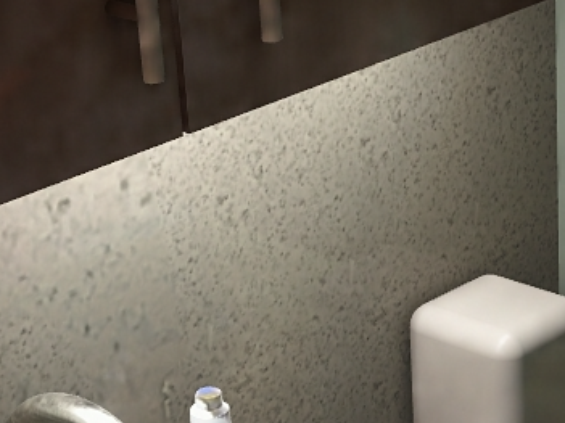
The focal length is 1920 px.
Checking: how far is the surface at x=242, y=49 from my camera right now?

1.15 m

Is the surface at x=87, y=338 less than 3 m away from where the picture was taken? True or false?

true

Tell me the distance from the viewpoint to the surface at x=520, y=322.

1.73 m

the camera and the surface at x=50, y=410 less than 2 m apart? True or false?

true

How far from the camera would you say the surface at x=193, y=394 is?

1.61 m

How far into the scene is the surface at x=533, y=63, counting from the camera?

1.84 m

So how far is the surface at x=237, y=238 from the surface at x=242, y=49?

0.48 m

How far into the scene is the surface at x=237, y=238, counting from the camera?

1.61 m

